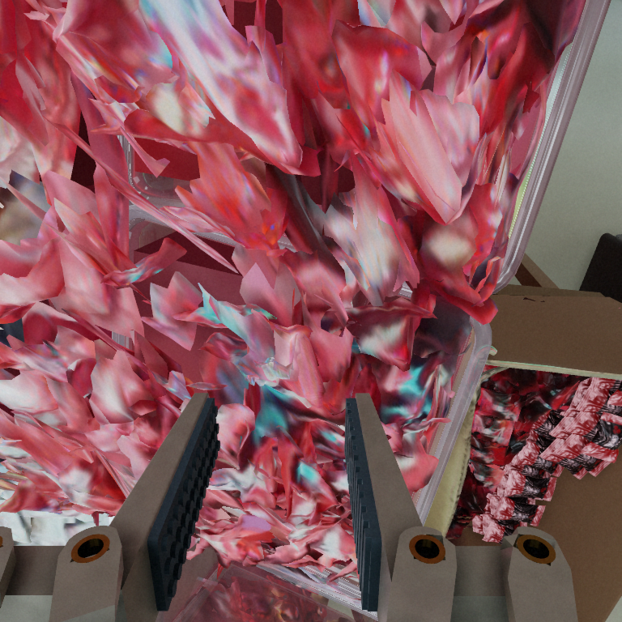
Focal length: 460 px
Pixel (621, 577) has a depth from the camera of 543mm.
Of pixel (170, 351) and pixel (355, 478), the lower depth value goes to pixel (355, 478).
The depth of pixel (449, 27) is 143mm.
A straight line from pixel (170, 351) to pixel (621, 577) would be 612mm long.
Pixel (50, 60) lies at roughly 169mm from the camera.
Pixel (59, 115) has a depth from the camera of 174mm.
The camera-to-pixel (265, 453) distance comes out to 199mm.
